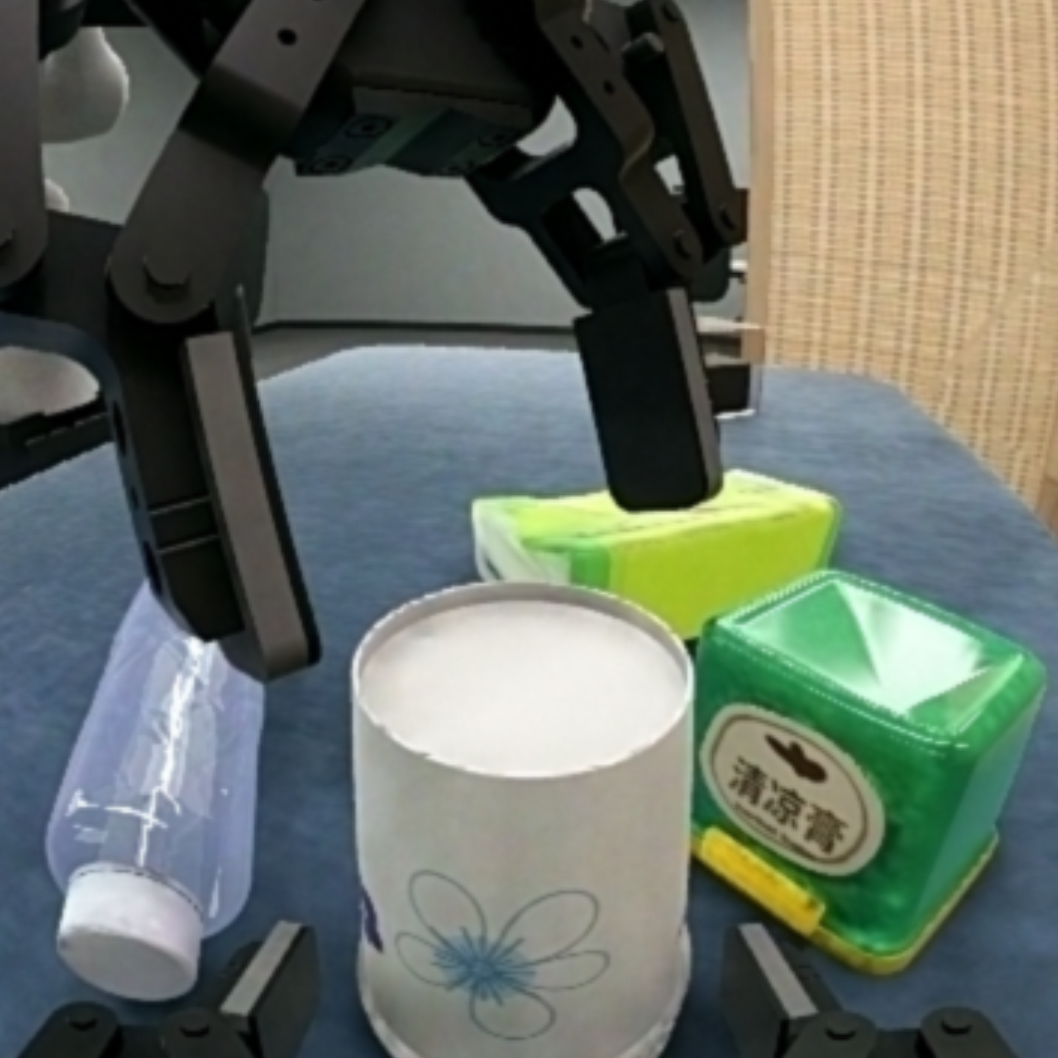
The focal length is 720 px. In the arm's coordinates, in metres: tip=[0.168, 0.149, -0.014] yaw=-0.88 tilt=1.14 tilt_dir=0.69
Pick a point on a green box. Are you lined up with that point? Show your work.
Green box: pixel (802, 709)
Going straight down, the gripper lands at: (520, 1005)
Offset right in the image ~ 0.064 m
Offset up in the image ~ 0.035 m
Image right, in the arm's axes = (cos(yaw), sin(yaw)) = (cos(-0.88), sin(-0.88)) = (0.637, -0.771)
Image up, in the arm's axes = (-sin(yaw), cos(yaw)) = (0.771, 0.637)
Move = offset right * image right + offset up * image up = 0.064 * (0.637, -0.771) + 0.035 * (0.771, 0.637) = (0.068, -0.027) m
Goal = tip + move = (0.168, 0.149) + (0.068, -0.027) = (0.236, 0.122) m
Length of the move = sqrt(0.068**2 + (-0.027)**2) = 0.073 m
Lined up (within 0.02 m)? 0.073 >= 0.02, so no
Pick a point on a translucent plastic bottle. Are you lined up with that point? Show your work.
Translucent plastic bottle: pixel (168, 688)
Going straight down, the gripper lands at: (520, 1005)
Offset right in the image ~ -0.095 m
Offset up in the image ~ 0.054 m
Image right, in the arm's axes = (cos(yaw), sin(yaw)) = (cos(-0.88), sin(-0.88)) = (0.637, -0.771)
Image up, in the arm's axes = (-sin(yaw), cos(yaw)) = (0.771, 0.637)
Move = offset right * image right + offset up * image up = -0.095 * (0.637, -0.771) + 0.054 * (0.771, 0.637) = (-0.019, 0.108) m
Goal = tip + move = (0.168, 0.149) + (-0.019, 0.108) = (0.149, 0.257) m
Length of the move = sqrt((-0.019)**2 + 0.108**2) = 0.110 m
Lined up (within 0.02 m)? 0.110 >= 0.02, so no
